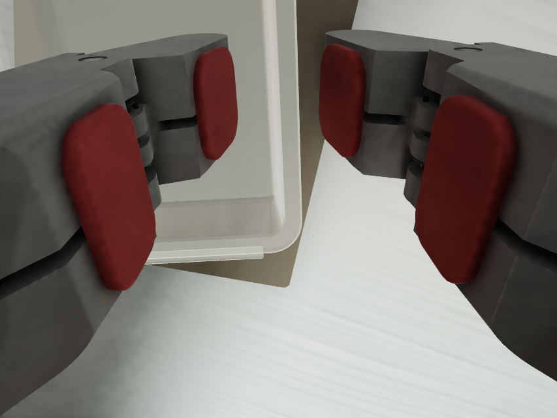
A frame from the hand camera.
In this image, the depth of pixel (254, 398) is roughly 27.5 cm.
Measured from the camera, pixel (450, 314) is 23.7 cm away.
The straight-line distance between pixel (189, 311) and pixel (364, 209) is 13.5 cm.
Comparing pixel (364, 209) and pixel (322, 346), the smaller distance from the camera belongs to pixel (364, 209).
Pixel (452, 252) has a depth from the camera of 6.4 cm.
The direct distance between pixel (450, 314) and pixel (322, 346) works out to 8.6 cm.
